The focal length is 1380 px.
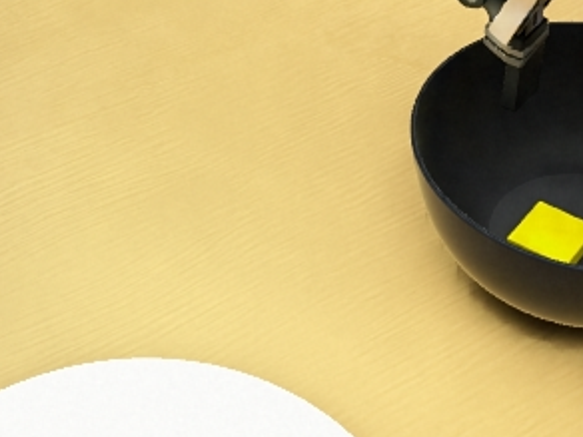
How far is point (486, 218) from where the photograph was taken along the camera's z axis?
25.84 inches

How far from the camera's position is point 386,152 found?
27.44 inches

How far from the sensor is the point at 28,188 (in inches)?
26.71

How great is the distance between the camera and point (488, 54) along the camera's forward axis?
25.97 inches

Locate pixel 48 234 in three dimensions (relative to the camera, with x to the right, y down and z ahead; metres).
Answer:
(-0.112, 0.008, 0.655)

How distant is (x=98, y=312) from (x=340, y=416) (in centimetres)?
12.1

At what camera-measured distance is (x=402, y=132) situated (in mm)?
708

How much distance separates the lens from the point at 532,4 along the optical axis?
1.776 feet

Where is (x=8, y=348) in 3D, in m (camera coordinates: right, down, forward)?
(-0.121, 0.056, 0.604)

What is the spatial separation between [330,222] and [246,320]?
73mm

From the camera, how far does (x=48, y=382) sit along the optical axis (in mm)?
566

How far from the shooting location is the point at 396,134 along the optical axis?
70.7 centimetres

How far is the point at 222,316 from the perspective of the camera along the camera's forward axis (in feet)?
2.024

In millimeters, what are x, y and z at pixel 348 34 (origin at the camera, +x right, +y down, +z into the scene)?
(32, -101, 769)

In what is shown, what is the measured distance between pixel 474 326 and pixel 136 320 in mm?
149
